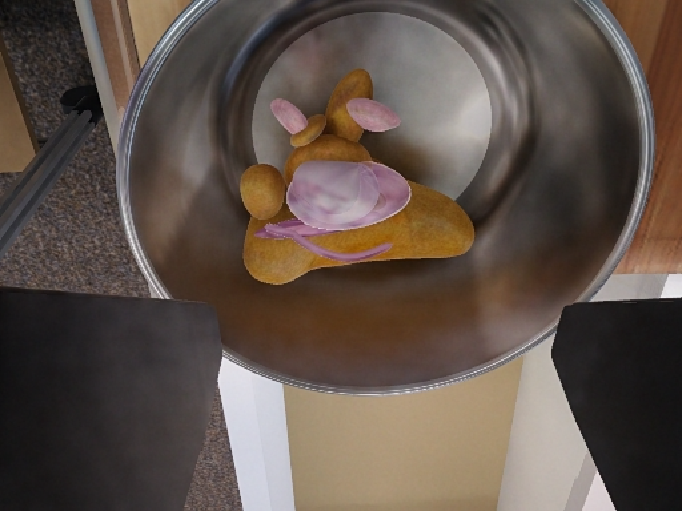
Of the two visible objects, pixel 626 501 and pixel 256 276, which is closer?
pixel 626 501

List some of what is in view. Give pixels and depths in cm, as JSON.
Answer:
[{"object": "lumpy orange-brown toy", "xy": [340, 209], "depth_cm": 14.0}]

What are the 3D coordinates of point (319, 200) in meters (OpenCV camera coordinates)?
(-0.005, -0.012, 0.138)

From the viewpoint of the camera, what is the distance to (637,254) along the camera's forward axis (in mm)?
203

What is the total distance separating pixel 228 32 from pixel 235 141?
38 millimetres

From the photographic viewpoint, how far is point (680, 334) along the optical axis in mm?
68

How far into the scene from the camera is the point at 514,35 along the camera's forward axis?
15.2 cm

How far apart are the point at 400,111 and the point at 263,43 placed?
41 millimetres

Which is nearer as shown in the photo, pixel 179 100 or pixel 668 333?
pixel 668 333

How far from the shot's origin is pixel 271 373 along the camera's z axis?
16.7cm

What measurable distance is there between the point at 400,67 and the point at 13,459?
0.463ft

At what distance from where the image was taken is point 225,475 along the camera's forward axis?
1136 millimetres

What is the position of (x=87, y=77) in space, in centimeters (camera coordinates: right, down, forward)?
(-28.7, -20.1, 69.6)

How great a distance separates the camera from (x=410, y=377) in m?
0.174

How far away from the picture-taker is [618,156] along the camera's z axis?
0.140 metres

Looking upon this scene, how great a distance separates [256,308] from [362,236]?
0.126ft

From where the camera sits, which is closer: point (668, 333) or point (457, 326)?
point (668, 333)

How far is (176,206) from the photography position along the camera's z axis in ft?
0.509
